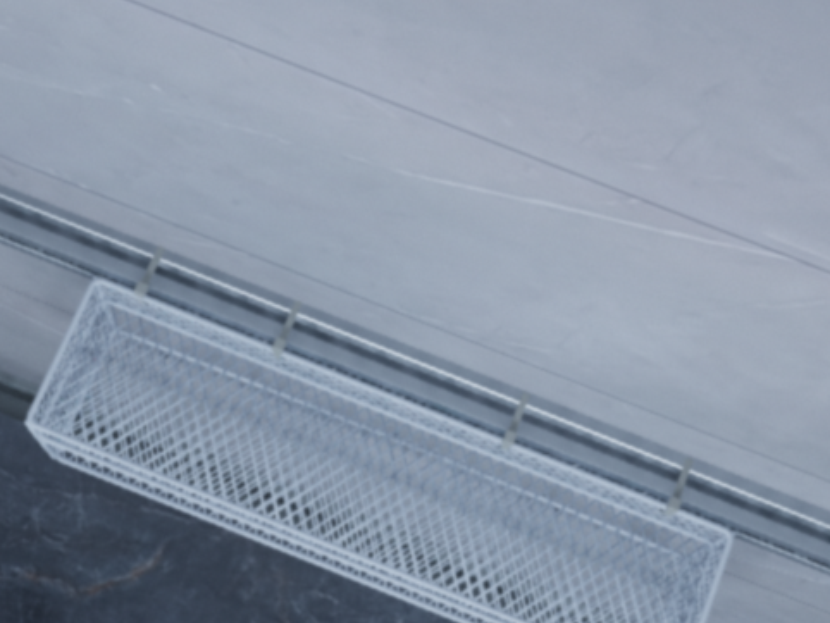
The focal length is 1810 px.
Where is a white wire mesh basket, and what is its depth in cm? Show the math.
Location: (35, 427)
Edge pixels: (63, 335), (714, 597)
Size in pixels = sqrt((714 - 63)^2 + (597 - 335)^2) = 702 px
True size: about 43.7 cm
Depth = focal length * true size / size in pixels = 1810 * 43.7 / 702 = 112.7 cm
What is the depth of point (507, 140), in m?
0.805
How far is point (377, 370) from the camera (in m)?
1.090
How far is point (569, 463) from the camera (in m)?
1.103
